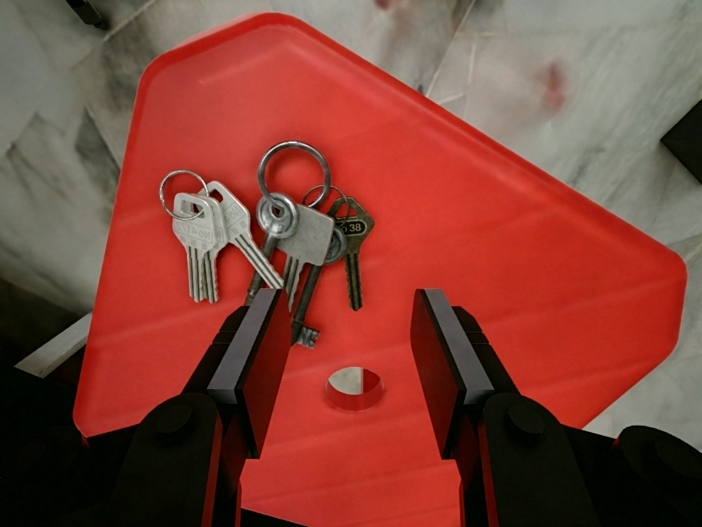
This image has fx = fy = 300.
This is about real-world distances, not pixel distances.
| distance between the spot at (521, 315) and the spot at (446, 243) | 5.6 cm |
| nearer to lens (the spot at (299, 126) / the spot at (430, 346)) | the spot at (430, 346) |
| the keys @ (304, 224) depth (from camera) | 12.2 cm |
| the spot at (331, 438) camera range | 18.3 cm |
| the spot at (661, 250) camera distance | 13.4 cm |
